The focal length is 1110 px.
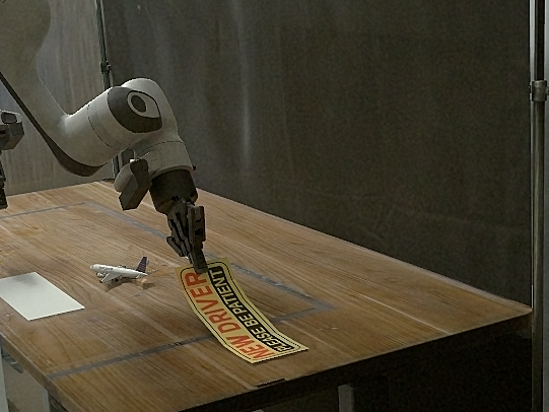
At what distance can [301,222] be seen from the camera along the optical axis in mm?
2367

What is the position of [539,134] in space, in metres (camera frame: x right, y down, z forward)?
(0.417, -0.113, 1.763)

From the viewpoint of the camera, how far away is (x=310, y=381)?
1551 millimetres

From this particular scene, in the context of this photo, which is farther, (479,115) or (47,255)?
(47,255)

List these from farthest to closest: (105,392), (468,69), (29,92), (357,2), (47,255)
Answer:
(47,255) → (357,2) → (468,69) → (29,92) → (105,392)

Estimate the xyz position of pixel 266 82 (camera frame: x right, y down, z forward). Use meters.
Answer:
(-0.018, -0.265, 2.394)

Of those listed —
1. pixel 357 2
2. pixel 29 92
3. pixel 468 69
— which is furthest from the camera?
pixel 357 2

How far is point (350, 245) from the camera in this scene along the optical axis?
2185 millimetres

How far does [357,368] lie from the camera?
5.218 ft

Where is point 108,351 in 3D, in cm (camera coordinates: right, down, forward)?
(-25.4, 22.2, 168.0)

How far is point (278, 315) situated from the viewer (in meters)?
1.801

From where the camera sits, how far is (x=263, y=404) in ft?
5.132

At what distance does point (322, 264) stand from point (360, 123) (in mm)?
292

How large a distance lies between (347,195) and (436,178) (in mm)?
273

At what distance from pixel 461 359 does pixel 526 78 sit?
1.727ft

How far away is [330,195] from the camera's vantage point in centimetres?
226.7

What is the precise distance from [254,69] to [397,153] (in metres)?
0.489

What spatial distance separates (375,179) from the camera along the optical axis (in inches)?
84.43

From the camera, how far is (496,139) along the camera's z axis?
73.04 inches

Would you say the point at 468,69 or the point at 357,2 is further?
the point at 357,2

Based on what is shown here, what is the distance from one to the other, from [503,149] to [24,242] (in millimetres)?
1057

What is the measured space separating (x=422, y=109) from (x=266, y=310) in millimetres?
473
